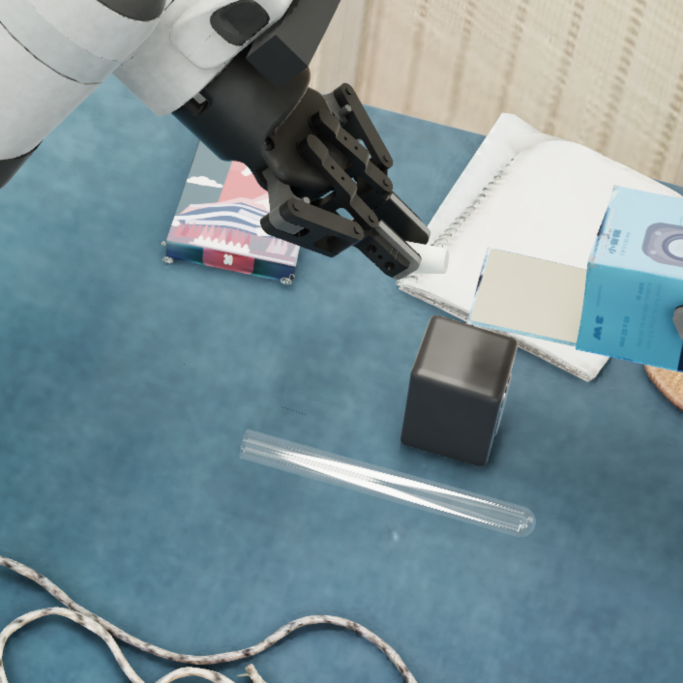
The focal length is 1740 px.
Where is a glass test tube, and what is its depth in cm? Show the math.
Pixel: (276, 453)
Edges: (242, 442), (534, 525)
Apparent span = √((534 − 242)² + (525 − 442)²) = 304 px
True span ≈ 19.2 cm
Distance = focal length × true span ÷ apparent span = 1740 × 19.2 ÷ 304 = 109.9 cm
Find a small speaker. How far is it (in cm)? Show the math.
Pixel: (460, 416)
Edges: (410, 377), (504, 404)
Apparent span = √((504 − 410)² + (404 − 377)²) = 98 px
True span ≈ 6.4 cm
Distance = focal length × true span ÷ apparent span = 1740 × 6.4 ÷ 98 = 113.6 cm
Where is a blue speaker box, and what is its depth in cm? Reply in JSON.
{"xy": [630, 275], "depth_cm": 99.0}
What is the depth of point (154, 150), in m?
1.370
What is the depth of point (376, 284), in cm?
127.0
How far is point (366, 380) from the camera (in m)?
1.199
